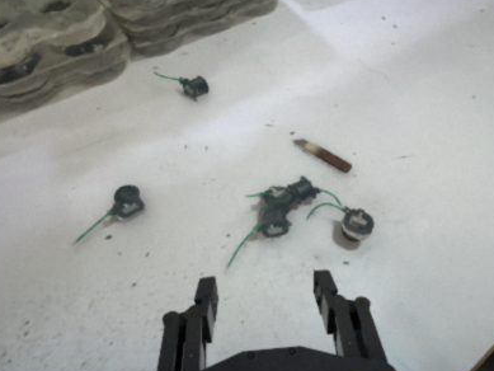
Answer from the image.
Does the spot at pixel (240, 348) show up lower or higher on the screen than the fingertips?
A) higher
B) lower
B)
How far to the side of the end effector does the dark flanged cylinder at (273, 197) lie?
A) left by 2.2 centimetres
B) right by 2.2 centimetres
B)
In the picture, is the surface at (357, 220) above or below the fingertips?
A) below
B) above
B)
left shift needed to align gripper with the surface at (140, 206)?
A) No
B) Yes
B)
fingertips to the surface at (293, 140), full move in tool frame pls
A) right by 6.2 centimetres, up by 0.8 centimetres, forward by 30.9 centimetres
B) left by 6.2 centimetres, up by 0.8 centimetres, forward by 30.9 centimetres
A)
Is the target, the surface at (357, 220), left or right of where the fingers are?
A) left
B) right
B)
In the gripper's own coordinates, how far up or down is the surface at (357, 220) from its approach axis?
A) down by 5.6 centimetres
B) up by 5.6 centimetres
A)
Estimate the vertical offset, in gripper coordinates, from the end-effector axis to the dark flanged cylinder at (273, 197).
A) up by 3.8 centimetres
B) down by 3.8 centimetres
B)
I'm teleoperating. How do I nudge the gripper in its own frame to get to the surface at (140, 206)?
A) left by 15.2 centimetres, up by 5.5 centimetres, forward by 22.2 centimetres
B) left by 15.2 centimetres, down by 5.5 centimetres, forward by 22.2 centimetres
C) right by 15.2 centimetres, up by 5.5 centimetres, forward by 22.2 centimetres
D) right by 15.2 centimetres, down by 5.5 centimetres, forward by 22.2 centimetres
B)
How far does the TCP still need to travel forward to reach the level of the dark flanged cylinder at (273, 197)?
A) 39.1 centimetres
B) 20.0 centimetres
B)
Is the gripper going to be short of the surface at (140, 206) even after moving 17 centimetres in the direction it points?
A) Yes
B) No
A)
